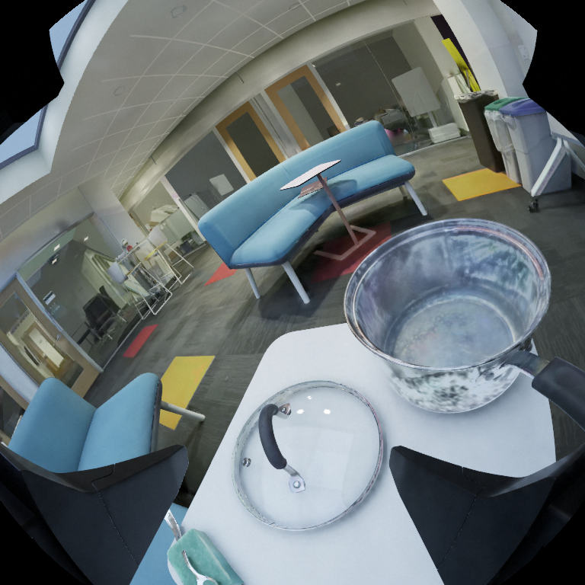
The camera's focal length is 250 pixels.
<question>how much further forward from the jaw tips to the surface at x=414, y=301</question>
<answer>~7.4 inches.</answer>
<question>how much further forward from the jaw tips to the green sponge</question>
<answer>~2.4 inches.</answer>
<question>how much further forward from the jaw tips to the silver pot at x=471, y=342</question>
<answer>~4.5 inches.</answer>
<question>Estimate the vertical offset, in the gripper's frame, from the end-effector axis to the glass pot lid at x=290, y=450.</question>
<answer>Down: 2.6 inches.</answer>
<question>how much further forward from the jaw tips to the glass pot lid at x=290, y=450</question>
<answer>~4.5 inches.</answer>
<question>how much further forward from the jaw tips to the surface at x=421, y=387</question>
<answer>~2.6 inches.</answer>
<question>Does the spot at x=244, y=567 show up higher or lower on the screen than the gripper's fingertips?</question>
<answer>Lower.</answer>
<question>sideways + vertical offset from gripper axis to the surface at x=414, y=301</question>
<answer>Right: 5.9 inches, then up: 2.9 inches.</answer>
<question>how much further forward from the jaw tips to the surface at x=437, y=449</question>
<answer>~2.8 inches.</answer>
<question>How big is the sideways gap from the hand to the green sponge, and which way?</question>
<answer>Left: 3.6 inches.</answer>
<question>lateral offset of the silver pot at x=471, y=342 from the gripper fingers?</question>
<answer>Right: 7.2 inches.</answer>
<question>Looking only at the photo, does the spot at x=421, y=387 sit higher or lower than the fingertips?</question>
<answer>Higher.</answer>
